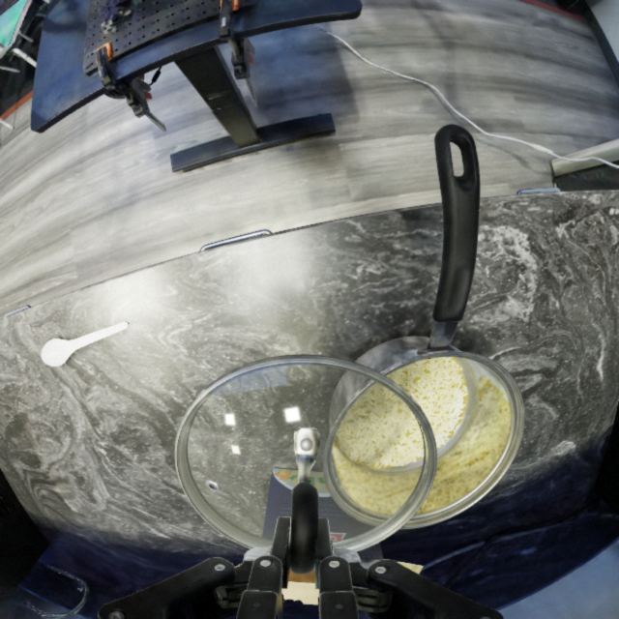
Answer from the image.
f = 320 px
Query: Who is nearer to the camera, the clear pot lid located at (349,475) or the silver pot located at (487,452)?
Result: clear pot lid
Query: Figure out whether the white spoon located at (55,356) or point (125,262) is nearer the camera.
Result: white spoon located at (55,356)
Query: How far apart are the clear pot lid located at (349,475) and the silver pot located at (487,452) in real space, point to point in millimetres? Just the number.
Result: 185
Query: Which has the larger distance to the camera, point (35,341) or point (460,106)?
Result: point (460,106)
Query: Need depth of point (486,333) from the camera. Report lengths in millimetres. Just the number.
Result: 303
